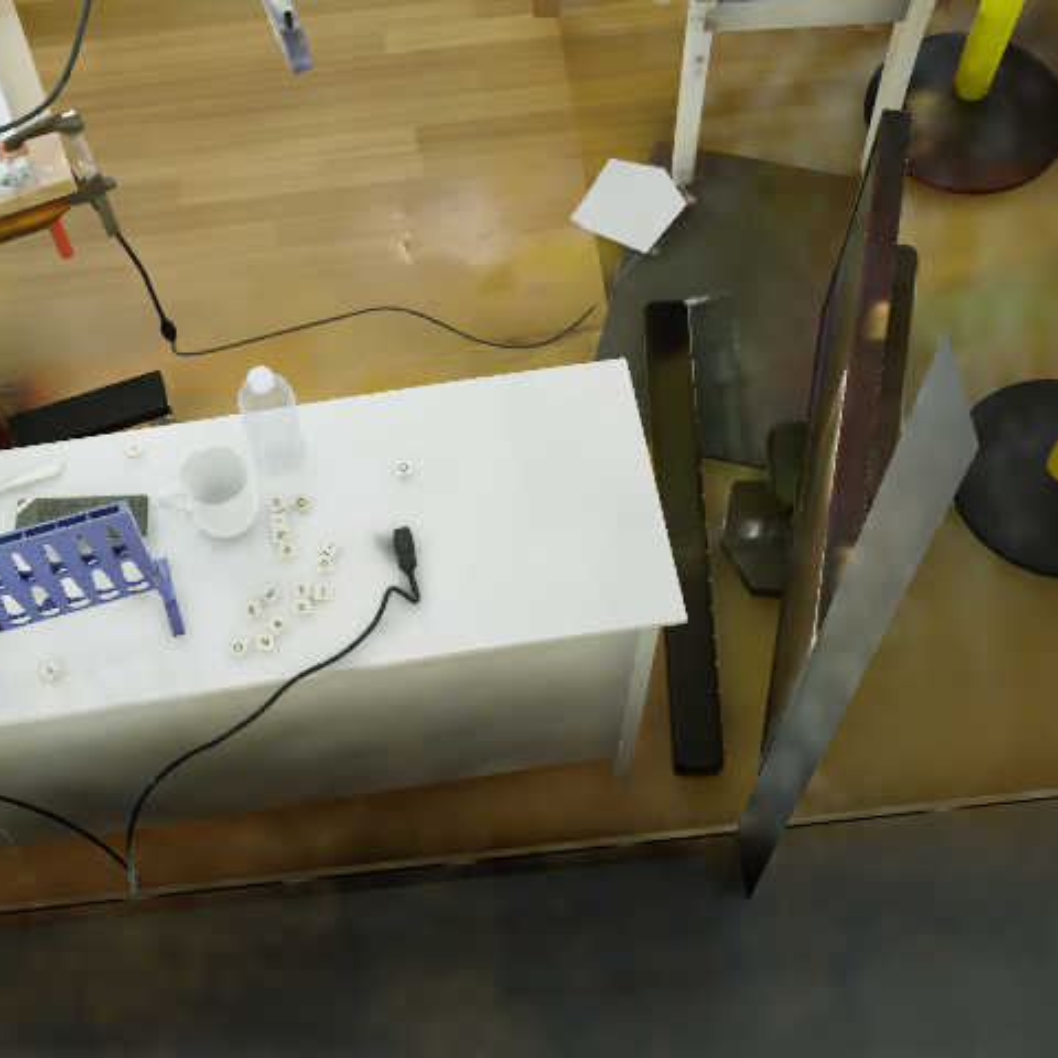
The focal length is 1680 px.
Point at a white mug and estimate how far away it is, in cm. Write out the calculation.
Position in the image: (206, 477)
Edges: (183, 465), (248, 526)
Size in the image = sqrt((248 - 183)**2 + (526 - 465)**2) = 89 px
Actual size ~ 10.8 cm
Distance = focal length * actual size / size in the image = 1680 * 10.8 / 89 = 203.9 cm
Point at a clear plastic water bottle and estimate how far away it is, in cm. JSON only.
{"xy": [258, 415], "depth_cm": 191.0}
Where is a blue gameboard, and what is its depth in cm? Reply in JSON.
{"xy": [51, 585], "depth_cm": 185.8}
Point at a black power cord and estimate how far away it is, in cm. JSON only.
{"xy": [404, 534], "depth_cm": 198.2}
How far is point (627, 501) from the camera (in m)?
2.00
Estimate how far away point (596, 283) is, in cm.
286.0
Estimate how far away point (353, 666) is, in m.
1.93
